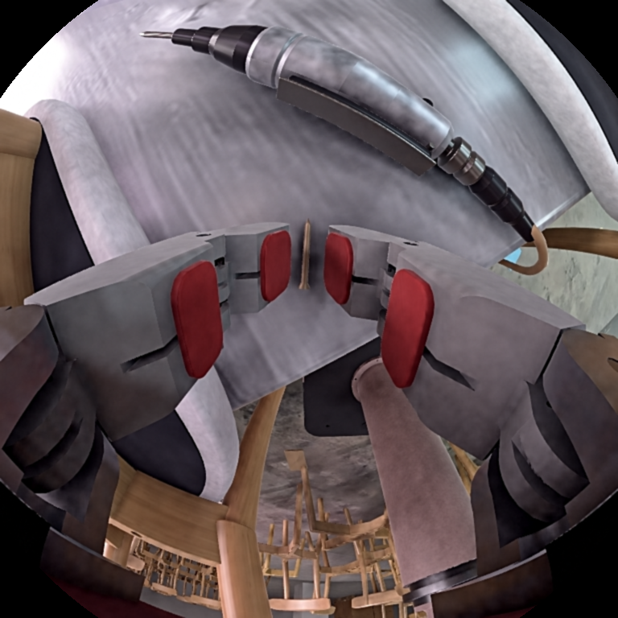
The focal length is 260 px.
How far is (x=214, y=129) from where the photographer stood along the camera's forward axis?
0.133 meters

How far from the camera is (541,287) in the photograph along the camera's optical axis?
2.996 feet

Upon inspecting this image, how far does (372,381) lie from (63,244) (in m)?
0.700

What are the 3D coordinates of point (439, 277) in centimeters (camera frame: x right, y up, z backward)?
(2.9, 0.7, -5.2)

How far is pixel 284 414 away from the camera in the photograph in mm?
1133

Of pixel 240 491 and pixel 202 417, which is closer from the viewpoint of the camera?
pixel 202 417

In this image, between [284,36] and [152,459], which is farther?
[152,459]

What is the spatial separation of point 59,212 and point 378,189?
20.7cm

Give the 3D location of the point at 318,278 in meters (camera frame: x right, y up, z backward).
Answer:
(0.006, 0.020, -0.166)

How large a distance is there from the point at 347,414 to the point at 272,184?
0.811m

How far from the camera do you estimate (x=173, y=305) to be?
0.053 m

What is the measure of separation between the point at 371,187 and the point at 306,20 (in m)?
0.145

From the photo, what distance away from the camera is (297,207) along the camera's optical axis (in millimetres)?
151

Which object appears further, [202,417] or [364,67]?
[202,417]

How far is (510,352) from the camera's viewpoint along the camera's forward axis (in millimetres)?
38

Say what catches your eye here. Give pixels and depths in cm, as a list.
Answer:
- brown hose (531, 270): 19.5 cm

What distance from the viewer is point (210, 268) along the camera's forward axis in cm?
6.6

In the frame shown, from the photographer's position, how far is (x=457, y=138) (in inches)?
4.45
